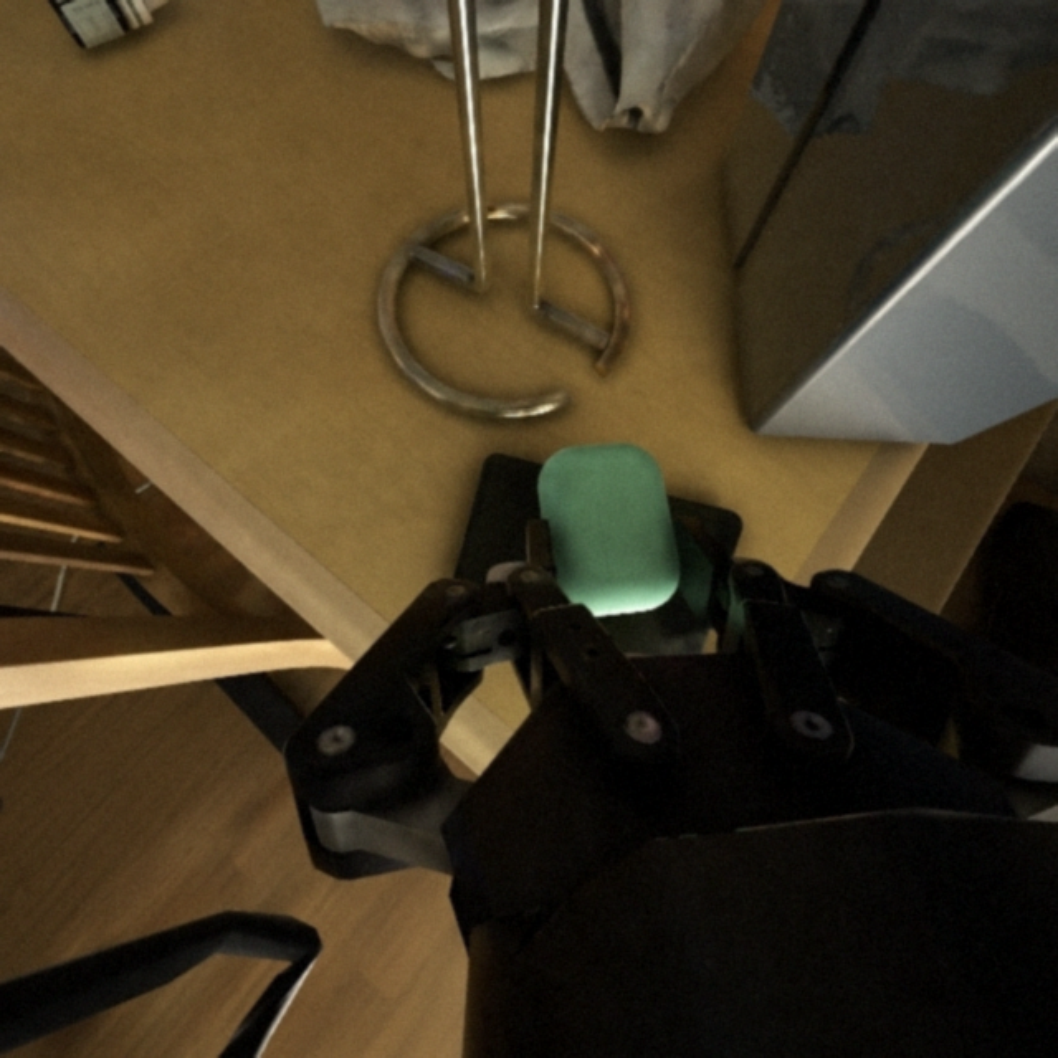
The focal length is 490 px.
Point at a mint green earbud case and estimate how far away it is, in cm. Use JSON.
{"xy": [605, 519], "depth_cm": 16.1}
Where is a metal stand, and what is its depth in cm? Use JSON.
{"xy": [543, 114], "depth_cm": 16.6}
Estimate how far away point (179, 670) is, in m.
0.354
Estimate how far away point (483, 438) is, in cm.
24.6
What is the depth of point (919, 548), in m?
0.318
